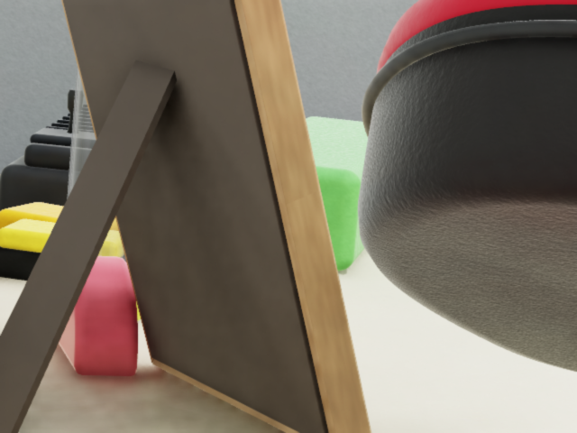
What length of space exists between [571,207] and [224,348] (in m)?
0.251

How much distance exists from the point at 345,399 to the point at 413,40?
182 millimetres

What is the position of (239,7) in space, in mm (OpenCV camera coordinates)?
(-14, -59, 581)

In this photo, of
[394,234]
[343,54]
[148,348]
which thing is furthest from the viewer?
[343,54]

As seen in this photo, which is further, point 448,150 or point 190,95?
point 190,95

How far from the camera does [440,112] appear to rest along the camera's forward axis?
1.475 feet

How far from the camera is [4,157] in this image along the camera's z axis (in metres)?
1.226

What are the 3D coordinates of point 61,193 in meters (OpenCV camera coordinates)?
(-0.103, -0.010, 0.942)

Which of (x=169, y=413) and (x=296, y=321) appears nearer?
(x=296, y=321)

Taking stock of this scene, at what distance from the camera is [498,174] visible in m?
0.434

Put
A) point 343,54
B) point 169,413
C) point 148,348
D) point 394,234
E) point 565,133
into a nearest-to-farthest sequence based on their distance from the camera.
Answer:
point 565,133 < point 394,234 < point 169,413 < point 148,348 < point 343,54

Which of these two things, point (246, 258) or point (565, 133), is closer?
point (565, 133)

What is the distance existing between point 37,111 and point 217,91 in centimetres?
63.3

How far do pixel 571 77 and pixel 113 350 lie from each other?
0.312 m

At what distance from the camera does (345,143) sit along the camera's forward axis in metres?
1.001

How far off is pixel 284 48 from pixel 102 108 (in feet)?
0.358

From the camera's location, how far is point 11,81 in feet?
3.998

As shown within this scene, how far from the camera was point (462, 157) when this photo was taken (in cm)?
44.0

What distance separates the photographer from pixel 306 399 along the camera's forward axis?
632 mm

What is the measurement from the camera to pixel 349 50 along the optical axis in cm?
127.4

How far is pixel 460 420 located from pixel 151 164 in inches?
5.35

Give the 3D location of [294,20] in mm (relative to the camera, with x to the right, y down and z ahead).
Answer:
(4, -119, 1260)

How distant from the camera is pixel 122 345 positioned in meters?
0.710
